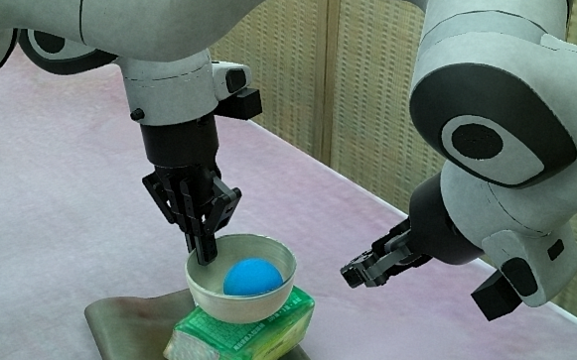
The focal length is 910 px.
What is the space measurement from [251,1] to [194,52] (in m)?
0.053

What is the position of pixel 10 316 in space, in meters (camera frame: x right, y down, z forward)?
(-0.336, 0.166, 1.089)

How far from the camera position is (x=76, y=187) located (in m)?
1.349

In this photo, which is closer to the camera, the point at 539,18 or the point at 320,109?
the point at 539,18

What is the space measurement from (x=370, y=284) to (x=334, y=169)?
3.714ft

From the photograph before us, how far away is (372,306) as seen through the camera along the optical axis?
3.639 ft

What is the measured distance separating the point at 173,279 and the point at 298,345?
205 mm

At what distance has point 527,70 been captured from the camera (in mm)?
554

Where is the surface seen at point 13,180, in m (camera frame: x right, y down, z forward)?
(-0.415, 0.001, 1.365)

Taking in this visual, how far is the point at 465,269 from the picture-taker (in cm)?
117.7

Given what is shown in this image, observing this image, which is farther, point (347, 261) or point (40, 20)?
point (347, 261)

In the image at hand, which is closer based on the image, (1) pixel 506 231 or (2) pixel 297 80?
(1) pixel 506 231

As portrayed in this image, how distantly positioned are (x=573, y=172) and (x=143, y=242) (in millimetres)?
744

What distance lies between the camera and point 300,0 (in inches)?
70.76

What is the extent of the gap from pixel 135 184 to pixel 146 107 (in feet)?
1.661

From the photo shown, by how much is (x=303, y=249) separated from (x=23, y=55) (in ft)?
2.804

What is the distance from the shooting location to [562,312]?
3.613ft

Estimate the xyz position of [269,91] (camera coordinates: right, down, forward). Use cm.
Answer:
(-4.1, -19.2, 198.1)

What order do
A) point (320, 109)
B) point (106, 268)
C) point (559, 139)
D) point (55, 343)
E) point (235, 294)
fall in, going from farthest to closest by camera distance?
point (320, 109) → point (106, 268) → point (55, 343) → point (235, 294) → point (559, 139)

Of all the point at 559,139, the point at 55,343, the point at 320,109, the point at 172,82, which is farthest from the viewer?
the point at 320,109

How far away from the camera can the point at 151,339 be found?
1030 mm

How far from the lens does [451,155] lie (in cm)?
59.0

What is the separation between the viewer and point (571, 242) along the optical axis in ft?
2.291
